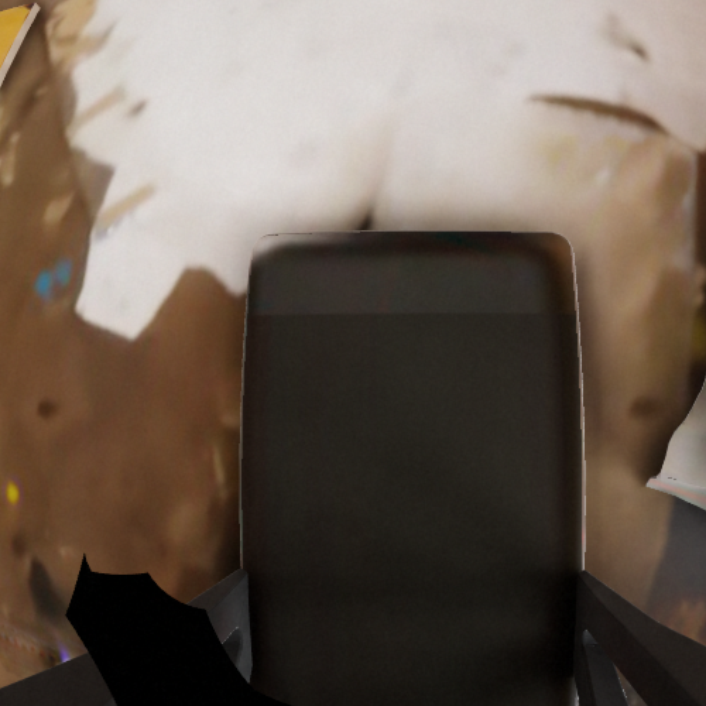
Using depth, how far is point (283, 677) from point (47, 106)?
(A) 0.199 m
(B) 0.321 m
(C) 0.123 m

(A)

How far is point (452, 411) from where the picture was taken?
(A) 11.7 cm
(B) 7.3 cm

(A)

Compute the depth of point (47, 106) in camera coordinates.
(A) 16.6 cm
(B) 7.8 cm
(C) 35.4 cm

(A)

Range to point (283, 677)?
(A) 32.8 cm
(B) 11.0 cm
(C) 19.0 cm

(B)

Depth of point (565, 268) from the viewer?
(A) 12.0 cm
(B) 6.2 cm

(A)

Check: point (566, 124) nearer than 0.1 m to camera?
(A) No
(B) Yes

(A)

